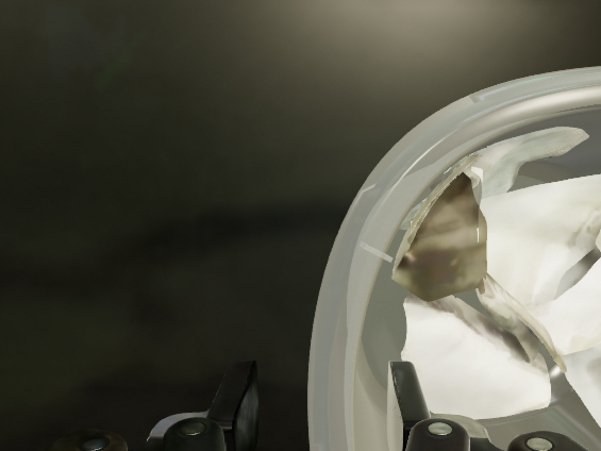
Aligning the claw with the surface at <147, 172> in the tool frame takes 2.2 inches to the left and 2.2 inches up.
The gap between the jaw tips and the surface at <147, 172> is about 3.5 inches.
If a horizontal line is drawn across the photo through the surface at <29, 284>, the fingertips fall below it.
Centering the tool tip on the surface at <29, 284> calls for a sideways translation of 3.6 inches to the left.
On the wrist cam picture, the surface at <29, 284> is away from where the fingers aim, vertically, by 0.9 inches up.
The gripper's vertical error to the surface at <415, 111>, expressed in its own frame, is 2.9 inches up.
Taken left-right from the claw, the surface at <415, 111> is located 1.3 inches to the right.
